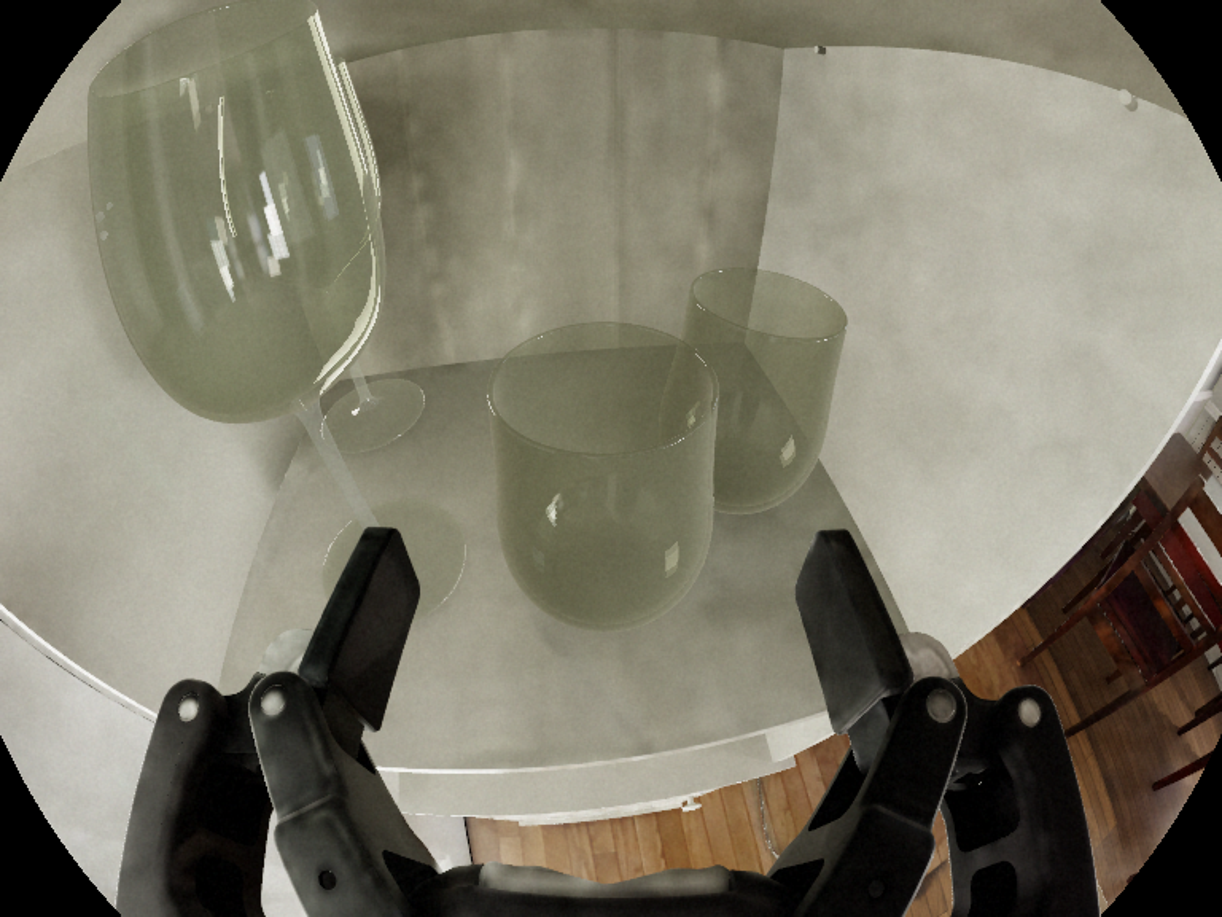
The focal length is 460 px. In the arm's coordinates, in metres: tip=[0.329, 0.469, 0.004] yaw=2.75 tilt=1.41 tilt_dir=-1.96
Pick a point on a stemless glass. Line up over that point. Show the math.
Stemless glass: at (613, 413)
Where the gripper would land: (607, 671)
Gap right in the image: about 0.003 m
Gap up in the image: about 0.085 m
Image right, in the arm's axes = (cos(yaw), sin(yaw)) = (cos(2.75), sin(2.75)) = (-0.924, 0.382)
Image up, in the arm's axes = (-sin(yaw), cos(yaw)) = (-0.382, -0.924)
Move = gap right * image right + gap up * image up = 0.003 * (-0.924, 0.382) + 0.085 * (-0.382, -0.924) = (-0.035, -0.077) m
Goal = tip + move = (0.329, 0.469) + (-0.035, -0.077) = (0.294, 0.392) m
Distance to move = sqrt((-0.035)^2 + (-0.077)^2) = 0.085 m
Lined up to begin with (within 0.02 m)? 0.085 >= 0.02, so no
